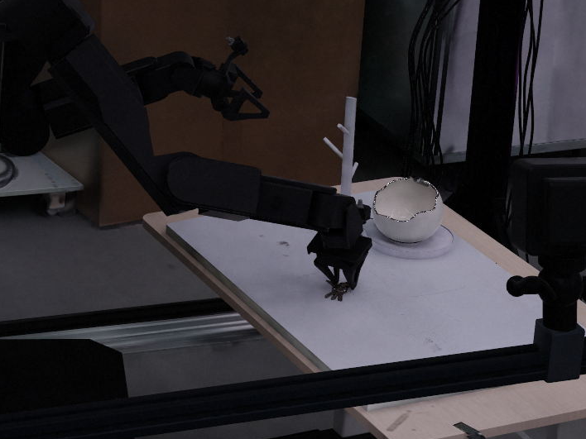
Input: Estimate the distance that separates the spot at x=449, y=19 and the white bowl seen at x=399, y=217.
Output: 5.2 feet
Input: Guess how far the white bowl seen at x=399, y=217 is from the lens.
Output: 14.3 feet
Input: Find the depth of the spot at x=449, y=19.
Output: 19.2 feet
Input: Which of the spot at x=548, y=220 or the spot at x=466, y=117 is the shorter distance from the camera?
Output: The spot at x=548, y=220
